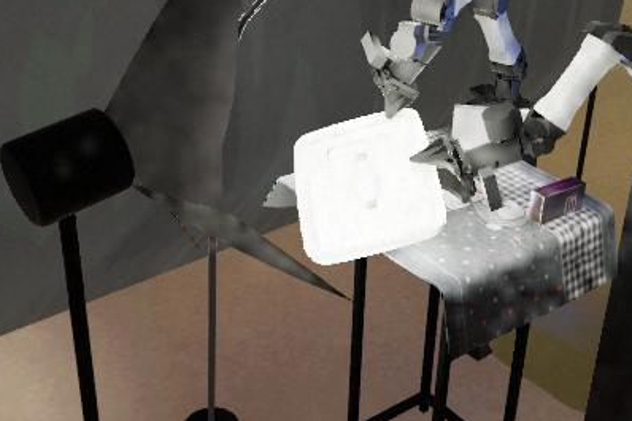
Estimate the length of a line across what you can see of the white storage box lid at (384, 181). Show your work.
Actual size ≈ 28.6 cm
Edge pixels: (297, 203), (436, 168)
Size in pixels = √((436 − 297)² + (203 − 168)²) = 143 px
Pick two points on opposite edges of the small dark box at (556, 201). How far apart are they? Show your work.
Actual size ≈ 7.2 cm
Edge pixels: (551, 184), (562, 217)
Size in pixels = √((562 − 551)² + (217 − 184)²) = 35 px
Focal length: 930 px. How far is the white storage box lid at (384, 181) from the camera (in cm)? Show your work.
Distance from the camera = focal length × actual size ÷ size in pixels = 930 × 28.6 ÷ 143 = 186.0 cm
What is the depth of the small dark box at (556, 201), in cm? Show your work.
Distance from the camera = focal length × actual size ÷ size in pixels = 930 × 7.2 ÷ 35 = 191.3 cm
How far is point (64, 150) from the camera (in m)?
1.214
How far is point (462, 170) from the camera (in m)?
1.788
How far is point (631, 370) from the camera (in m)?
2.192
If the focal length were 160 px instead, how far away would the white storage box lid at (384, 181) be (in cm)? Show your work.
Distance from the camera = focal length × actual size ÷ size in pixels = 160 × 28.6 ÷ 143 = 32.0 cm
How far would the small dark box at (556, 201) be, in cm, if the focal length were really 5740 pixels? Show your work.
Distance from the camera = focal length × actual size ÷ size in pixels = 5740 × 7.2 ÷ 35 = 1180.8 cm
